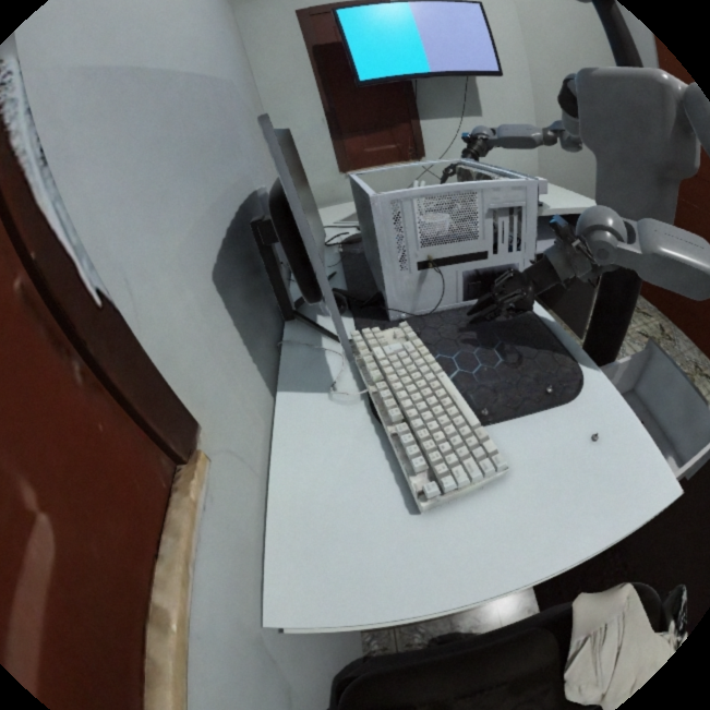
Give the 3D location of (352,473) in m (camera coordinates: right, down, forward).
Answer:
(-0.002, 0.164, 0.412)

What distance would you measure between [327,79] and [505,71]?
3.413ft

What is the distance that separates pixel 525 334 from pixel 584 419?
8.56 inches

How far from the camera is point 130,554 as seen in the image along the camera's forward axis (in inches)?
5.80

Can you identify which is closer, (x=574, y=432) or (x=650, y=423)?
(x=574, y=432)

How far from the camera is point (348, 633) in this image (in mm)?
630

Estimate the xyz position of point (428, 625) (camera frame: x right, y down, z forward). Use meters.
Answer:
(0.266, 0.904, 0.757)

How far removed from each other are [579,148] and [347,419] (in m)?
1.228

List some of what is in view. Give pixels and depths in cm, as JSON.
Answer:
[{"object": "black monitor", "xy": [287, 212], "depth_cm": 44.0}, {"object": "white keyboard", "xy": [448, 430], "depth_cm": 39.8}, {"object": "beige cloth", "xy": [580, 604], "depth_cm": 30.8}, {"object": "white pc case", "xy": [478, 242], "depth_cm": 56.9}]

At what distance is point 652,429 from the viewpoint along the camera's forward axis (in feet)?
1.627

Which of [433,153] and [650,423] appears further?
[433,153]

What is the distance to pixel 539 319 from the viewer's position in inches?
22.91

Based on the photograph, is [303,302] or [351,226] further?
[351,226]

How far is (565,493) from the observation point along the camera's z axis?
318 millimetres

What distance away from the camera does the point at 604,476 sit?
0.314 m

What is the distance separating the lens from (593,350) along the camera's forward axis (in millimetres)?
772

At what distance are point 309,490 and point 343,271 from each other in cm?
67.4

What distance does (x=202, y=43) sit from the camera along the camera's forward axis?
0.416 m
